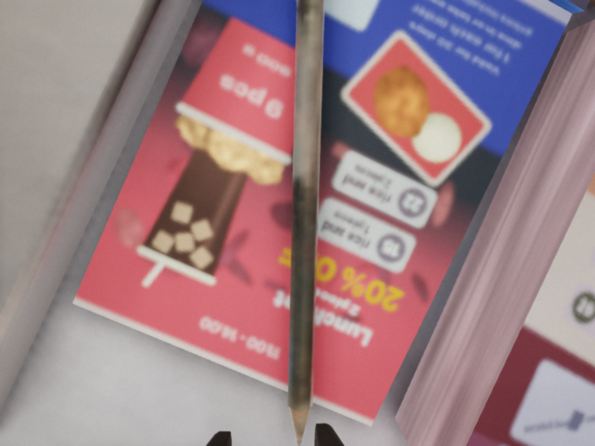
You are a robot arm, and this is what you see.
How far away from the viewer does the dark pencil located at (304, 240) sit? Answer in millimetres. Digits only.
157
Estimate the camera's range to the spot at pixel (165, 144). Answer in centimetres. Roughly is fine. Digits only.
16
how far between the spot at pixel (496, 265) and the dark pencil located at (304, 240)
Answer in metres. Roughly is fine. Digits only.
0.06
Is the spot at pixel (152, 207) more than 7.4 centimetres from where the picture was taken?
yes
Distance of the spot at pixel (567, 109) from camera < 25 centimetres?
yes
